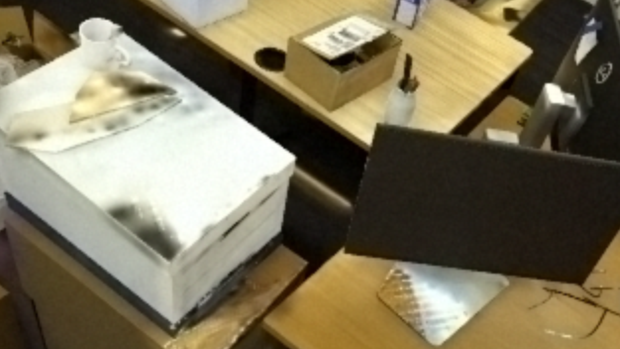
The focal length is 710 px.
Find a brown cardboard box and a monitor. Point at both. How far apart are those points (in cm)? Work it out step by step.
Brown cardboard box: at (355, 32), depth ≈ 168.1 cm
Monitor: at (482, 234), depth ≈ 141.4 cm
Difference in the image plane ≈ 54.5 cm
Depth difference = 168.1 − 141.4 = 26.7 cm
Straight-line distance = √(difference in the image plane² + depth difference²) = √(54.5² + 26.7²) = 60.7 cm
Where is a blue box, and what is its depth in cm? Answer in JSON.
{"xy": [416, 0], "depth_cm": 189.2}
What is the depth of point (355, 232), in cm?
140.5
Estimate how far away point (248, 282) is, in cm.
153.3
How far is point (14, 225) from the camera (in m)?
1.49
